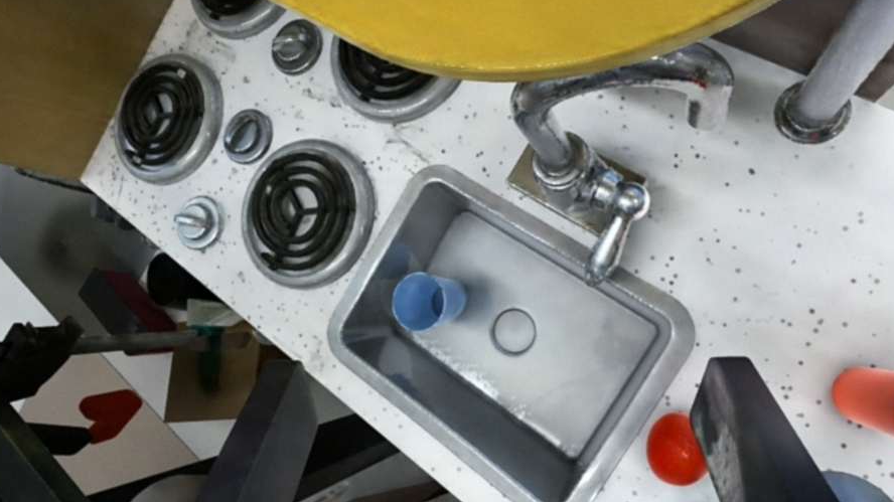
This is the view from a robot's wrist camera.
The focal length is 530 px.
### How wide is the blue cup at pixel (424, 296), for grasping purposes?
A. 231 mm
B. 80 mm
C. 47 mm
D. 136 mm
C

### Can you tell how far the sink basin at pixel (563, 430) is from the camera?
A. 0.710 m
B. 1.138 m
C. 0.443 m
C

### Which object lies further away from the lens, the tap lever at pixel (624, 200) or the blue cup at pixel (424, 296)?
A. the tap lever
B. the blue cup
B

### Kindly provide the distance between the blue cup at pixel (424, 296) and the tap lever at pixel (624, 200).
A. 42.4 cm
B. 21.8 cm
B

